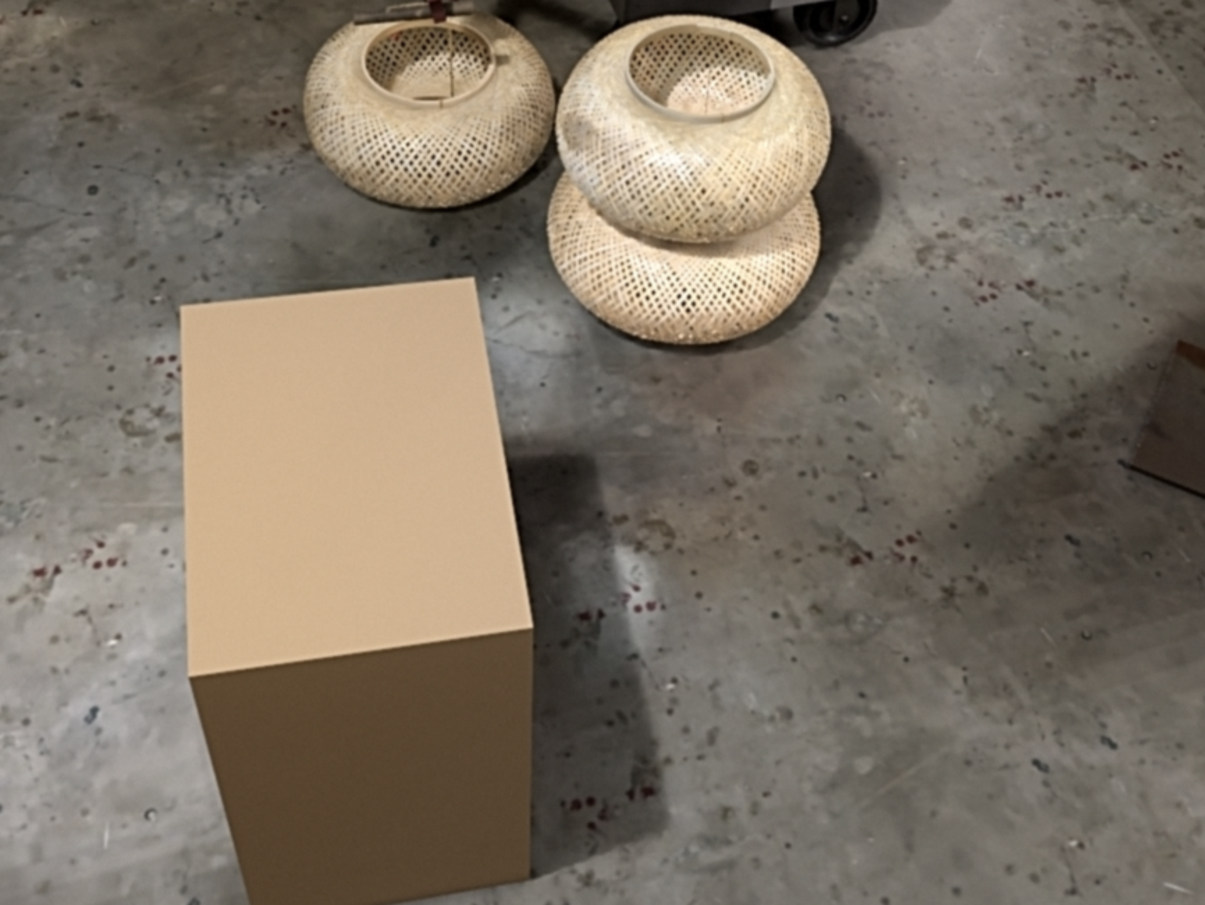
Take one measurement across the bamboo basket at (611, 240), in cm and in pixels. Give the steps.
Real size ≈ 42.8 cm
Edge pixels: (549, 250), (809, 274)
Apparent size = √((809 − 549)² + (274 − 250)²) = 261 px
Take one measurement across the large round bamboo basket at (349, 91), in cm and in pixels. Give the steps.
Real size ≈ 45.7 cm
Edge pixels: (306, 125), (553, 97)
Apparent size = √((553 − 306)² + (125 − 97)²) = 249 px
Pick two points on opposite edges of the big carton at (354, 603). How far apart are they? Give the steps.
Real size ≈ 34.5 cm
Edge pixels: (186, 620), (525, 586)
Apparent size = √((525 − 186)² + (620 − 586)²) = 341 px
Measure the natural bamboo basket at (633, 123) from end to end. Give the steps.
Real size ≈ 43.0 cm
Edge pixels: (555, 128), (830, 128)
Apparent size = 830 − 555 = 275 px
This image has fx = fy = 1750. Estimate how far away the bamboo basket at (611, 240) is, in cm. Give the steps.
Depth = focal length × real size ÷ apparent size = 1750 × 42.8 ÷ 261 = 287.0 cm
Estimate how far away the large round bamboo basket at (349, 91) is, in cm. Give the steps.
Depth = focal length × real size ÷ apparent size = 1750 × 45.7 ÷ 249 = 321.2 cm
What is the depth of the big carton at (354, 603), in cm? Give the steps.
Depth = focal length × real size ÷ apparent size = 1750 × 34.5 ÷ 341 = 177.1 cm
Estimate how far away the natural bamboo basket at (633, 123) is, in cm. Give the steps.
Depth = focal length × real size ÷ apparent size = 1750 × 43.0 ÷ 275 = 273.6 cm
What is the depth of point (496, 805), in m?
2.09
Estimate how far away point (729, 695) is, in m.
2.48
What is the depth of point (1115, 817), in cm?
241.4
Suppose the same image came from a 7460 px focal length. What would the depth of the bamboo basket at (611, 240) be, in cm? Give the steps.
Depth = focal length × real size ÷ apparent size = 7460 × 42.8 ÷ 261 = 1223.3 cm
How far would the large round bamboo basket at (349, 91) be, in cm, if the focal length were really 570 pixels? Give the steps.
Depth = focal length × real size ÷ apparent size = 570 × 45.7 ÷ 249 = 104.6 cm
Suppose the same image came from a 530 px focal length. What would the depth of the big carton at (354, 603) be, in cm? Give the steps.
Depth = focal length × real size ÷ apparent size = 530 × 34.5 ÷ 341 = 53.6 cm
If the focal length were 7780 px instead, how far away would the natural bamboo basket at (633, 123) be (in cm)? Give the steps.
Depth = focal length × real size ÷ apparent size = 7780 × 43.0 ÷ 275 = 1216.5 cm
